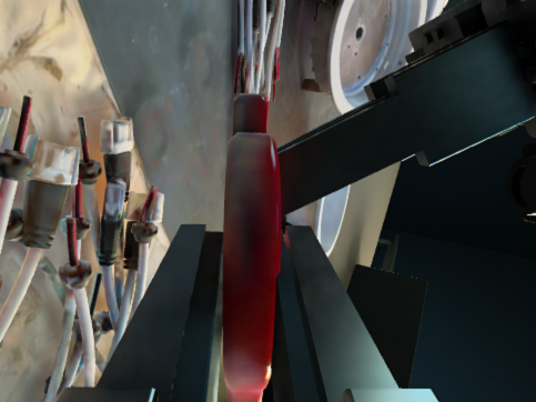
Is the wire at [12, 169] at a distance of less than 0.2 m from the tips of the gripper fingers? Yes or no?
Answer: Yes.
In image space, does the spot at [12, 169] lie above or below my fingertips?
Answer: Above.
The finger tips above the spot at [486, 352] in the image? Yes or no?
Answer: Yes.
